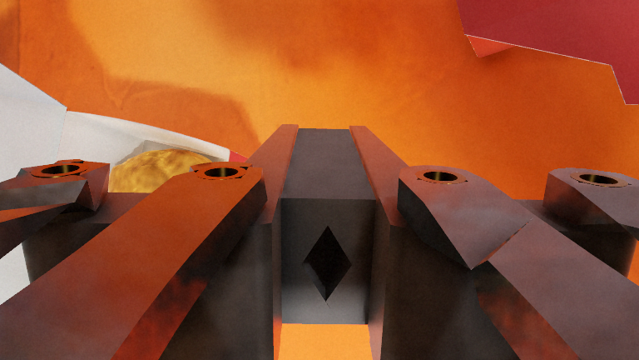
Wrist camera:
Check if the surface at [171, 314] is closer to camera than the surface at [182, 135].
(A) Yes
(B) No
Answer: (A) Yes
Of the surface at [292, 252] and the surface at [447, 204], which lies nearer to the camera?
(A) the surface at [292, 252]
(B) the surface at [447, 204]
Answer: (B) the surface at [447, 204]
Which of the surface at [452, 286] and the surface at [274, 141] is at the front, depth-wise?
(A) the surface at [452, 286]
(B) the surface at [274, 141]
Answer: (A) the surface at [452, 286]
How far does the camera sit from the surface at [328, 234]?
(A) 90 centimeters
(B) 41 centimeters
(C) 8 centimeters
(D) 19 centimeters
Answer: (C) 8 centimeters
